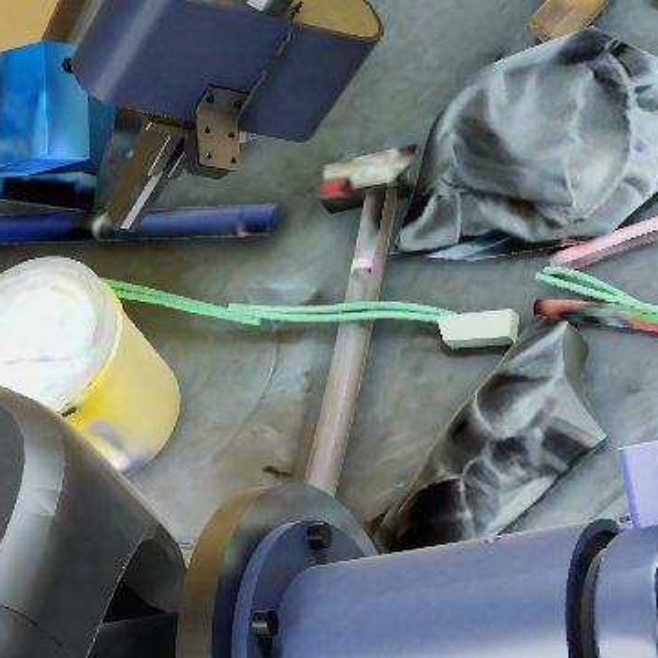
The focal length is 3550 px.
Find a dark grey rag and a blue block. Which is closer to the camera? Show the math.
Dark grey rag: at (529, 386), depth ≈ 202.7 cm
Blue block: at (31, 148), depth ≈ 225.6 cm
Depths: 202.7 < 225.6
Closer: dark grey rag
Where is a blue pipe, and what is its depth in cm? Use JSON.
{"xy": [200, 220], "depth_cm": 223.3}
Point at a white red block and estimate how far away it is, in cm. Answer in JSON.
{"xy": [377, 189], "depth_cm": 217.2}
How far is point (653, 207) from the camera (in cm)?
209.9
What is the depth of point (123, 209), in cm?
205.3
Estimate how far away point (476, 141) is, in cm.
213.8
